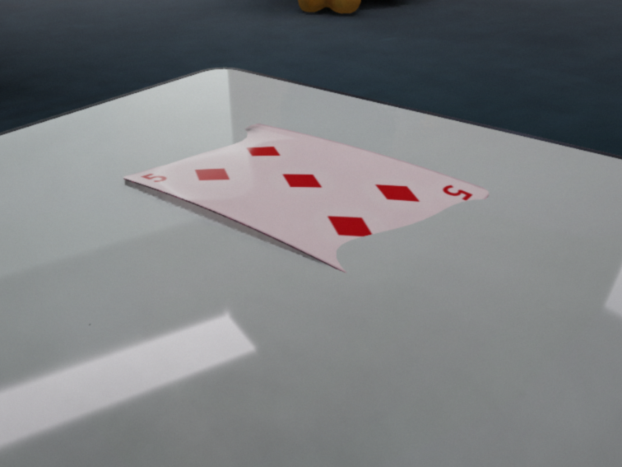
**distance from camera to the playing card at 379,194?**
181mm.

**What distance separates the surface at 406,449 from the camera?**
106mm.

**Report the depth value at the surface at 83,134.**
225mm.

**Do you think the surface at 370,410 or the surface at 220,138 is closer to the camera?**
The surface at 370,410.

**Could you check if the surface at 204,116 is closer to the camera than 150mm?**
Nope.

